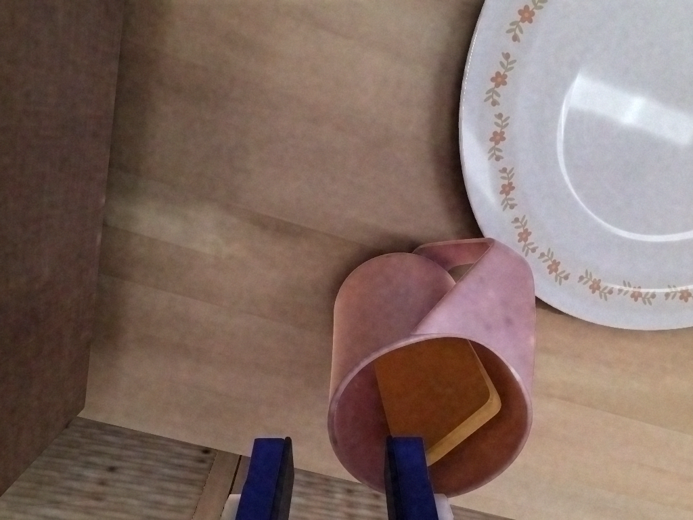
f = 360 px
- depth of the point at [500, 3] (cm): 16.6
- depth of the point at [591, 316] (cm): 21.7
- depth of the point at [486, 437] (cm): 16.2
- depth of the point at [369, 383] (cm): 21.4
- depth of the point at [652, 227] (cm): 21.5
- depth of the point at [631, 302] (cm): 21.7
